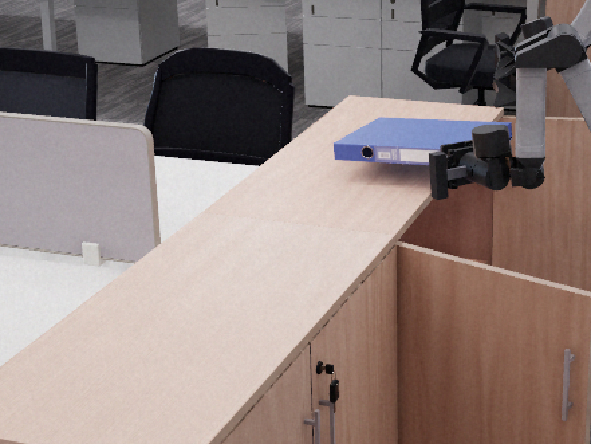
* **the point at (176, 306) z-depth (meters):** 2.28
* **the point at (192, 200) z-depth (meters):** 3.19
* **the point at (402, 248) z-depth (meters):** 2.55
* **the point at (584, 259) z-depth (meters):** 3.40
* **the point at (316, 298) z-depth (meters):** 2.29
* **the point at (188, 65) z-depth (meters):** 3.76
